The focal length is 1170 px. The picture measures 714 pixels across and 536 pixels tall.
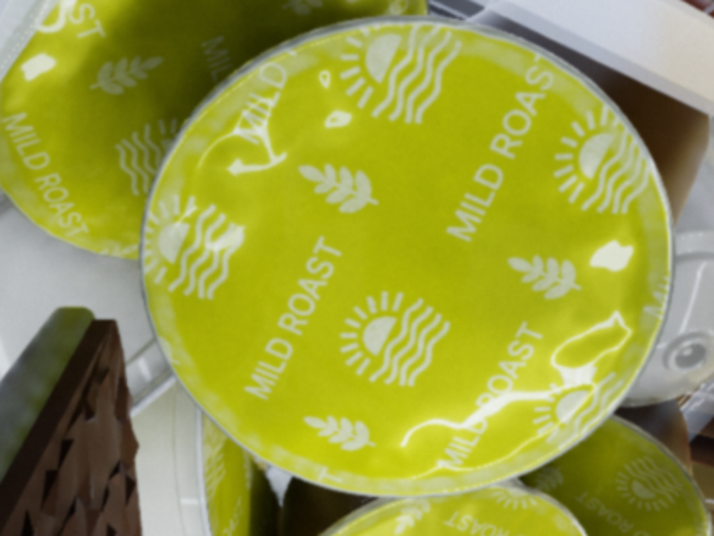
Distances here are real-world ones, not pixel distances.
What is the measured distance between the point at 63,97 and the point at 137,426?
0.056 meters

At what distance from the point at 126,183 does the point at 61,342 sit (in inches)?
1.40

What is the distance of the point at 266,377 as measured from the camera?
0.120m

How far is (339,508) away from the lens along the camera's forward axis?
0.562 ft

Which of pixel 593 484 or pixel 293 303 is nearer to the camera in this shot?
pixel 293 303

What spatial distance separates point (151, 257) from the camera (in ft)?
0.379

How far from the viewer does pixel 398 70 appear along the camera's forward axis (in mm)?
105

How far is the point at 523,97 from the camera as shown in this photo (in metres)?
0.106

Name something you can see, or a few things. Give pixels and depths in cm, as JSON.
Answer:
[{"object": "coffee capsule", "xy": [324, 278], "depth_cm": 11.4}]

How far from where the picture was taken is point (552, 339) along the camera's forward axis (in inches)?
4.58

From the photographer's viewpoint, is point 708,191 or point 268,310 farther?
point 708,191

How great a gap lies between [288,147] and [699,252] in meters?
0.090

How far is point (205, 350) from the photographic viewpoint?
0.392ft

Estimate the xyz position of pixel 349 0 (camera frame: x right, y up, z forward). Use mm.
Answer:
(-1, 30, 130)

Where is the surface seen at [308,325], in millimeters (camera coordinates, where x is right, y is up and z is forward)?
(-5, -6, 116)

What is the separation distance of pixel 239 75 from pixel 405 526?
82 mm

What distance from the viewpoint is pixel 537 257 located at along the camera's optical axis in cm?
11.2

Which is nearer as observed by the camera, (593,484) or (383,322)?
(383,322)
